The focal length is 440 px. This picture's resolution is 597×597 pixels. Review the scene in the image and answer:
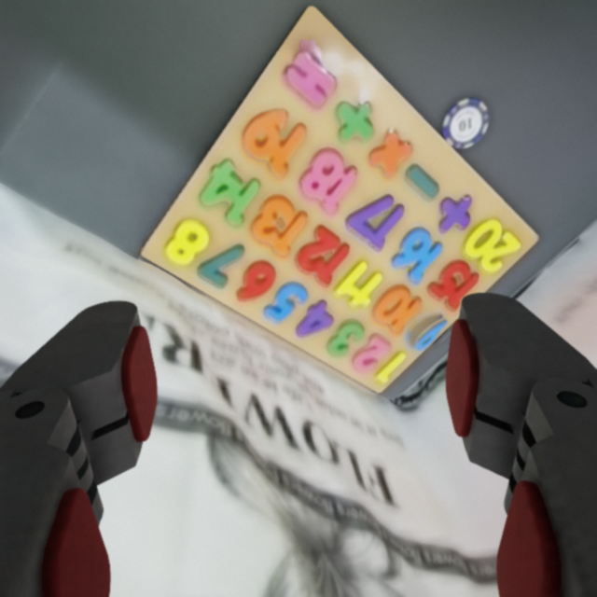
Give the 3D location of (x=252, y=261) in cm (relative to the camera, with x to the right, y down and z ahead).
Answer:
(-4.1, -3.3, 39.2)

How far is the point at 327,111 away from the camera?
340 millimetres

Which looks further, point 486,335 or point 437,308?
point 437,308

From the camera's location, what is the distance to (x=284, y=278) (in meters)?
0.406

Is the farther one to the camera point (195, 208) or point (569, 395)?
point (195, 208)

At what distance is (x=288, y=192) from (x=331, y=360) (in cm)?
18.4

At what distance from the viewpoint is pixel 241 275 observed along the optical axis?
0.397 meters

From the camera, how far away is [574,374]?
0.109 meters

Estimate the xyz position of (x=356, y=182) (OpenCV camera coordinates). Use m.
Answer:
(0.049, -0.097, 0.371)

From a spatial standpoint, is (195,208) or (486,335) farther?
(195,208)

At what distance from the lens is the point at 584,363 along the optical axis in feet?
0.372

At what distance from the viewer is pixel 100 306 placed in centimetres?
15.0

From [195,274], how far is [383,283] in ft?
0.577

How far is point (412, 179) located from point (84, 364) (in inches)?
12.60

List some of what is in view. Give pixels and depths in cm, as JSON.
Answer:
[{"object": "number puzzle", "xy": [335, 195], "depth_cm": 37.0}]

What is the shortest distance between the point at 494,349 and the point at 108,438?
10.8 cm

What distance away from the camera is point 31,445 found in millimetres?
91

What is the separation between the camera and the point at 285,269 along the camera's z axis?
0.401 meters
